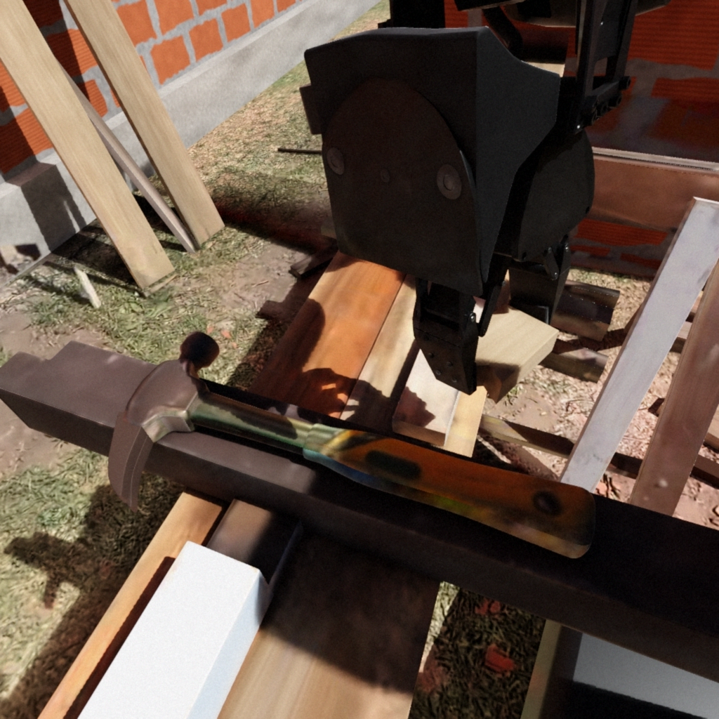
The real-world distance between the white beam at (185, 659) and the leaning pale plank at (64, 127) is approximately 164.4 cm.
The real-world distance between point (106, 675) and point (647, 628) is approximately 30.9 cm.
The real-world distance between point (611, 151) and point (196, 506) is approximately 82.4 cm.
